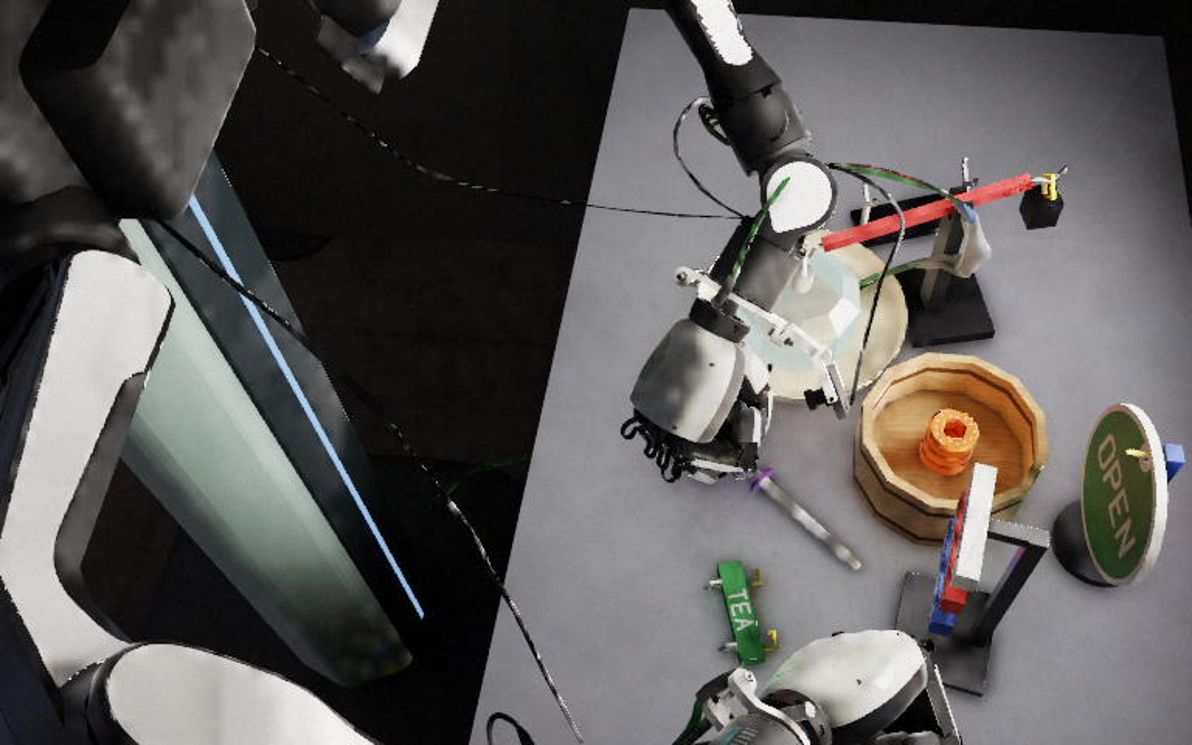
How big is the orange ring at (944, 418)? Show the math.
True span ≈ 3.9 cm
Edges: (928, 425), (975, 441)
Span in pixels = √((975 - 928)² + (441 - 425)²) = 50 px
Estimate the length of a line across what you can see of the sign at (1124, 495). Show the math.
True span ≈ 13.6 cm
Edges: (1124, 403), (1124, 586)
Span in pixels = 586 - 403 = 183 px
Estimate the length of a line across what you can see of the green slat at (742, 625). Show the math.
True span ≈ 8.6 cm
Edges: (728, 562), (752, 664)
Span in pixels = √((752 - 728)² + (664 - 562)²) = 105 px
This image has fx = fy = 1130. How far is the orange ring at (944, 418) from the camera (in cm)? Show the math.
Distance = focal length · true span / span in pixels = 1130 · 3.9 / 50 = 88.1 cm
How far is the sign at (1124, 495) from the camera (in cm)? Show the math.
Distance = focal length · true span / span in pixels = 1130 · 13.6 / 183 = 84.0 cm
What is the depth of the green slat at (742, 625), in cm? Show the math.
Distance = focal length · true span / span in pixels = 1130 · 8.6 / 105 = 92.6 cm
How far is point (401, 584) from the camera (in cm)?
136.3
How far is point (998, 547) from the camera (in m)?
0.947
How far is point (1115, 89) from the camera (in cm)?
121.7
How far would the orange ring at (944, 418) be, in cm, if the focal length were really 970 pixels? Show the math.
Distance = focal length · true span / span in pixels = 970 · 3.9 / 50 = 75.7 cm
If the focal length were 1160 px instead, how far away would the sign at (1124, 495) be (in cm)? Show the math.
Distance = focal length · true span / span in pixels = 1160 · 13.6 / 183 = 86.2 cm
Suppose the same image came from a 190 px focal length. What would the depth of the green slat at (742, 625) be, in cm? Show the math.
Distance = focal length · true span / span in pixels = 190 · 8.6 / 105 = 15.6 cm
